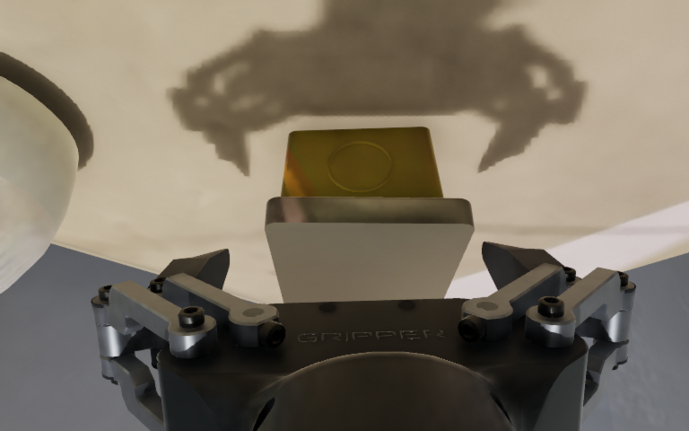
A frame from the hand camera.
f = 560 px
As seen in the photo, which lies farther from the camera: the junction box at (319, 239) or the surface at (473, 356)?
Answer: the junction box at (319, 239)
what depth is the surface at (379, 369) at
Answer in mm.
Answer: 87 mm
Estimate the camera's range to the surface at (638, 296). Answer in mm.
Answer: 1090 mm
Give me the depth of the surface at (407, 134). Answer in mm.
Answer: 222 mm
